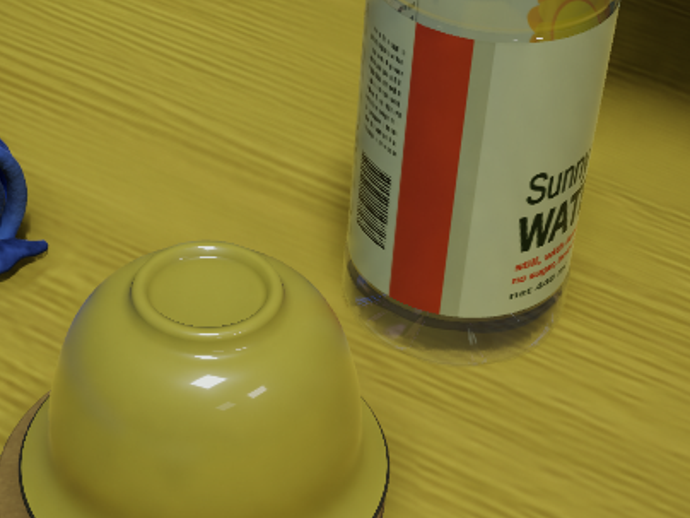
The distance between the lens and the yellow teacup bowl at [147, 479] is 13.6 in.
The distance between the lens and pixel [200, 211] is 18.8 in.
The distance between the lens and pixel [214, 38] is 21.8 in.
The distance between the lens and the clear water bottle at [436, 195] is 15.5 in.
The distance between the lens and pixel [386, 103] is 15.3 in.
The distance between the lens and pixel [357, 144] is 16.2 in.
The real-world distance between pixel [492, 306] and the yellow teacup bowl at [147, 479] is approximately 4.4 in.
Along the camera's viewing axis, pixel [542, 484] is 15.7 in out.
